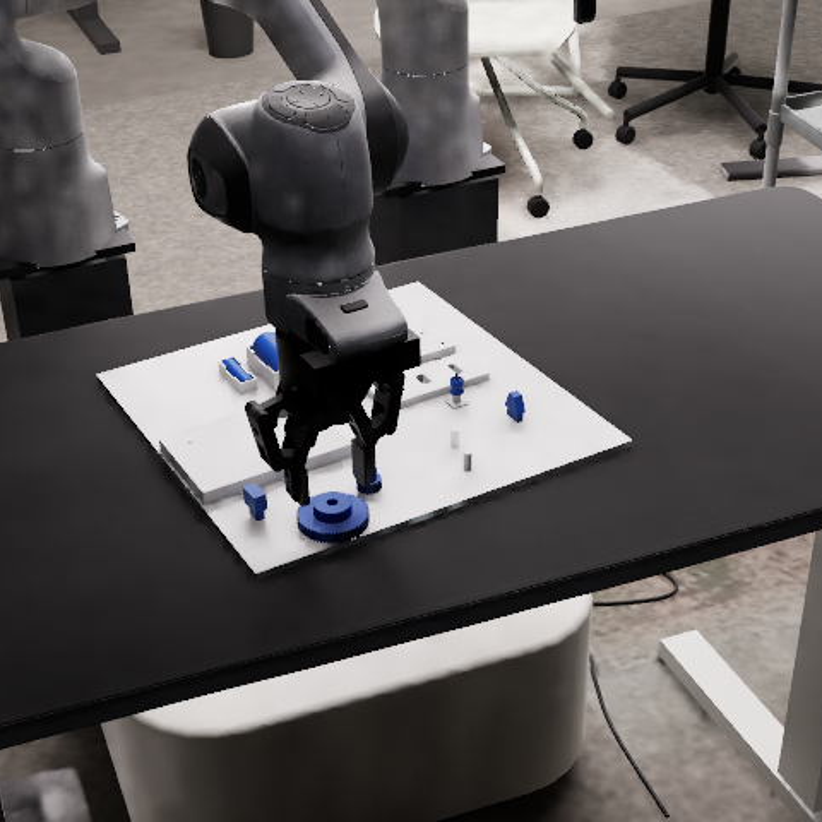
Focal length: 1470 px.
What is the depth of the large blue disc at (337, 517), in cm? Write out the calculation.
Actual span ≈ 6.3 cm
Opposite edges: (296, 517), (369, 517)
Apparent span = 369 - 296 = 73 px
Depth = focal length * actual span / apparent span = 1470 * 6.3 / 73 = 126.9 cm
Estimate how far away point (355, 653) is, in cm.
116.1
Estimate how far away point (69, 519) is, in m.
1.301
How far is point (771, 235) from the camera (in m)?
1.705
